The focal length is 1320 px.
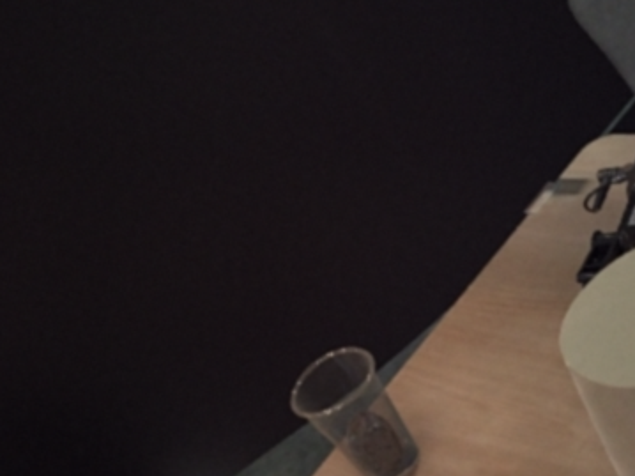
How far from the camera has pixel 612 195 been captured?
44.97 inches

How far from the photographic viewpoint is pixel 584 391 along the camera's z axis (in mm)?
792

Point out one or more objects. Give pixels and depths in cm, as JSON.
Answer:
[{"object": "clear plastic cup", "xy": [344, 416], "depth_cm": 95.7}]

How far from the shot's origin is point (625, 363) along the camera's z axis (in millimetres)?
764

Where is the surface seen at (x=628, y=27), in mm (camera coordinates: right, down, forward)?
(236, -160, 995)

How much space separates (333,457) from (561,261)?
0.25 meters

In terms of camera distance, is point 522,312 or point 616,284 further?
point 522,312

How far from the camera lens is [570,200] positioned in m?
1.17

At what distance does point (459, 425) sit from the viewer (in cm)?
101.4

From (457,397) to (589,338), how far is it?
0.26m

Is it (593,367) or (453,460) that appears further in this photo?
(453,460)

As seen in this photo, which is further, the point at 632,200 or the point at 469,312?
the point at 469,312

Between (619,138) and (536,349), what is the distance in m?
0.27

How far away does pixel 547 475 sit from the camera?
3.022 feet

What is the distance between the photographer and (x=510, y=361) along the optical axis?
1.04 m

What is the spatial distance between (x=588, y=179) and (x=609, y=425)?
0.43m

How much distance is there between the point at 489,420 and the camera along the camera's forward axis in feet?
3.28

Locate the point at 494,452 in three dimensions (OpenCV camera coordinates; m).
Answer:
(0.130, 0.158, 0.969)
